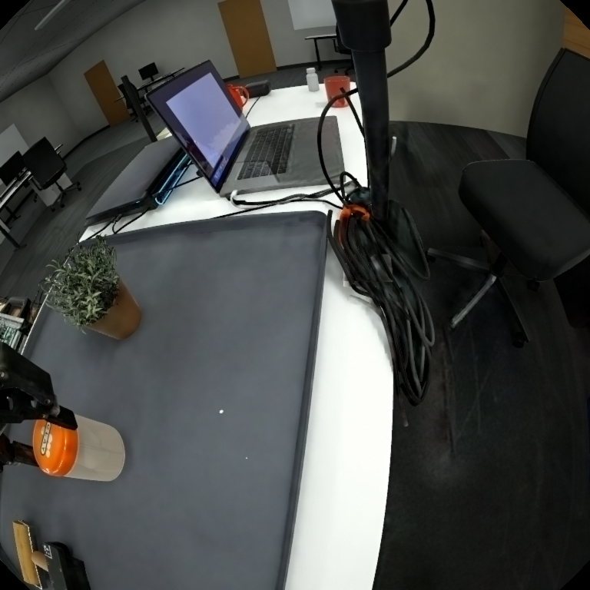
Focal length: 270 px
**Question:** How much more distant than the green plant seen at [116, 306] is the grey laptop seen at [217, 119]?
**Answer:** 21.6 centimetres

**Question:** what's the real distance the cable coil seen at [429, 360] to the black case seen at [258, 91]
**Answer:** 115.8 centimetres

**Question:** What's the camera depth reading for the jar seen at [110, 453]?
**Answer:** 20.3 centimetres

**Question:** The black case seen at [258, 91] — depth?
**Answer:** 91.1 centimetres

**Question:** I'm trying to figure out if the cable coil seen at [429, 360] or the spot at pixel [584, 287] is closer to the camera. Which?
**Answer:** the cable coil seen at [429, 360]

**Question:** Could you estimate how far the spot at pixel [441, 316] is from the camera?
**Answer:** 107.4 centimetres

